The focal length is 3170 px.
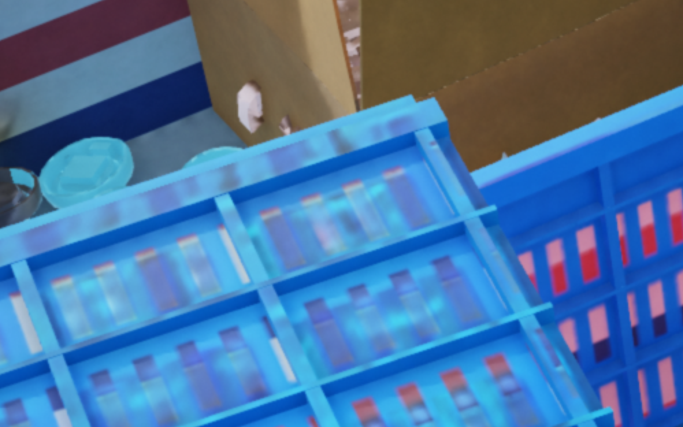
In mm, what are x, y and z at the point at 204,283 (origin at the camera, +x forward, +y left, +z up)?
(2038, 88, -45)

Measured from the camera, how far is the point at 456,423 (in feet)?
6.277

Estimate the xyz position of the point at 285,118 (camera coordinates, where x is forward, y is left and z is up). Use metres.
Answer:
(2.912, 0.052, 0.087)

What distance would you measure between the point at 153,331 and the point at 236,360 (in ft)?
0.197

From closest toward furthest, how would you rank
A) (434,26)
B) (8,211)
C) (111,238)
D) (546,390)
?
(546,390), (111,238), (434,26), (8,211)

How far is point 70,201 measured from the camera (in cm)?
303.0

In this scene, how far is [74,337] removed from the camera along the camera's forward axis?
2021 mm

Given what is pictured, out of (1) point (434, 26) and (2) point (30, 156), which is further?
(2) point (30, 156)

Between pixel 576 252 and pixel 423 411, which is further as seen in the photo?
pixel 576 252

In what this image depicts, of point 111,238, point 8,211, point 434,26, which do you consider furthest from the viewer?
point 8,211

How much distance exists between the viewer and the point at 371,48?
2673 millimetres

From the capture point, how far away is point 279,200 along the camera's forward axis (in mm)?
2085

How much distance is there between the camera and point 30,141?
310.9 cm

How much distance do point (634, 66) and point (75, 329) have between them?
0.921 m

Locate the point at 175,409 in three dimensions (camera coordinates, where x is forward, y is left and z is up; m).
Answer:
(1.960, 0.102, -0.121)

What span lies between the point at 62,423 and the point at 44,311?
92mm

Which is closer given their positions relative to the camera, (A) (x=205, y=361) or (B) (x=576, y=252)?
(A) (x=205, y=361)

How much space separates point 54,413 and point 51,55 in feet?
3.695

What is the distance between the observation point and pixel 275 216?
207.4 centimetres

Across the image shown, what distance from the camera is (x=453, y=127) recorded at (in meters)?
2.744

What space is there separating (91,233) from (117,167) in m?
0.994

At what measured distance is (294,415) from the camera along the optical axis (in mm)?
1940

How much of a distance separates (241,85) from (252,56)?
8.8cm
